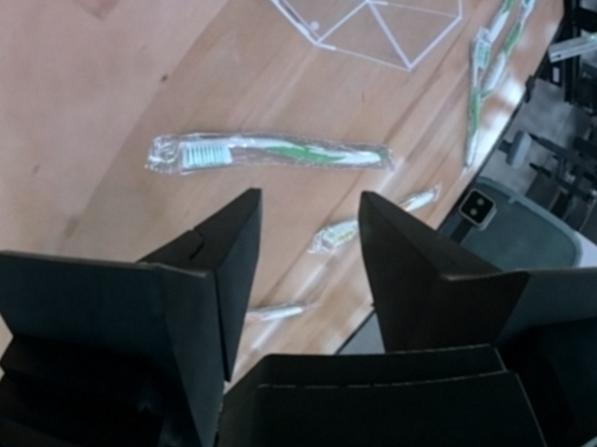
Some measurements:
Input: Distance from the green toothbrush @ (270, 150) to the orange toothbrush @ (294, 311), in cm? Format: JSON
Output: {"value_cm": 17.9}
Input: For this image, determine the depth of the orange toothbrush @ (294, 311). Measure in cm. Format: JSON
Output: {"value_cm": 33.7}
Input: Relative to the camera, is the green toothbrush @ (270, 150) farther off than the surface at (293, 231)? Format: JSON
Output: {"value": false}
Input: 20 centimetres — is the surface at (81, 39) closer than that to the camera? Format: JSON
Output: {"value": true}
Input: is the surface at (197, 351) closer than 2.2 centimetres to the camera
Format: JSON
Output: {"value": false}
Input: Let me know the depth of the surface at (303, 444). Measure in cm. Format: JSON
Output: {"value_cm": 1.6}
